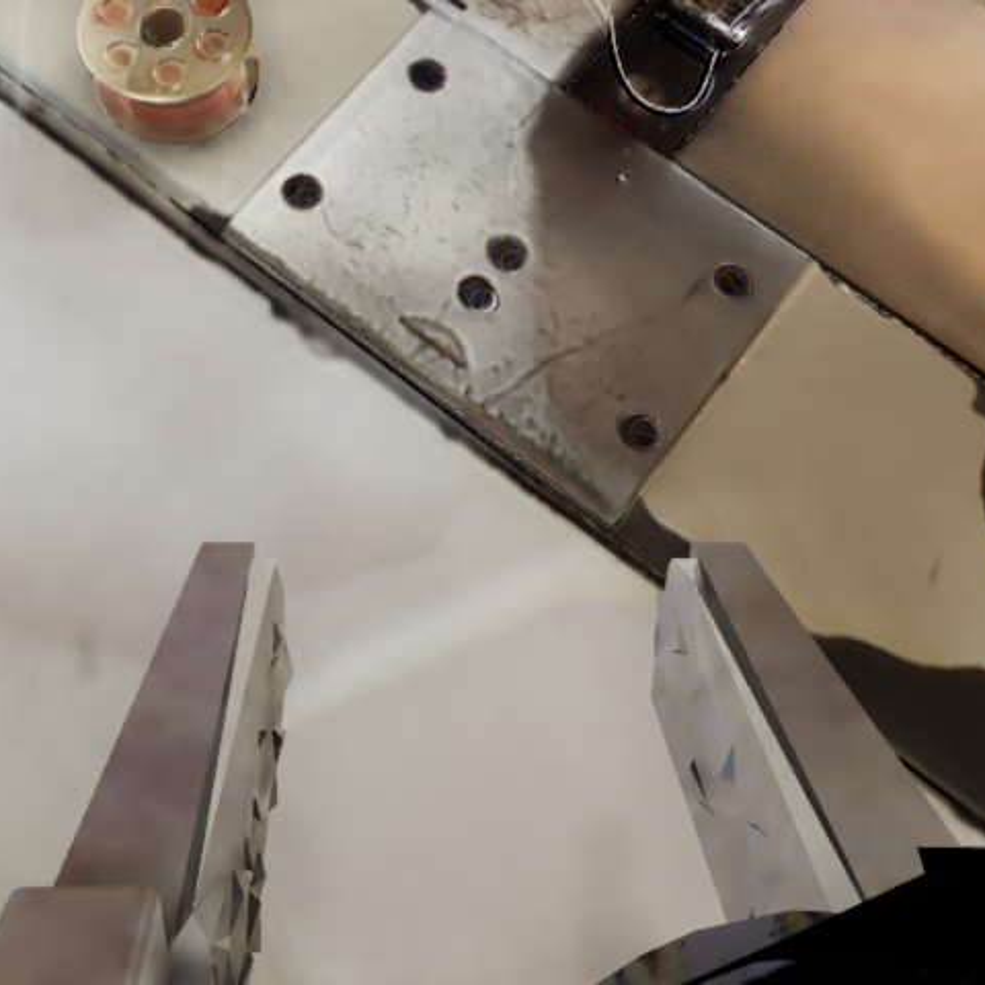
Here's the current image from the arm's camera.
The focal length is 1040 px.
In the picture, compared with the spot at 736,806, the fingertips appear higher.
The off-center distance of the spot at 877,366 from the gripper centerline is 6.5 cm right.
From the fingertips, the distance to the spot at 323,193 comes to 9.2 cm.
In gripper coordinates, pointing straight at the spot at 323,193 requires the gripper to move up.
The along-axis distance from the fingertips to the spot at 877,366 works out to 7.0 cm.
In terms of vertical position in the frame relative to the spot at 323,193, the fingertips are further down.
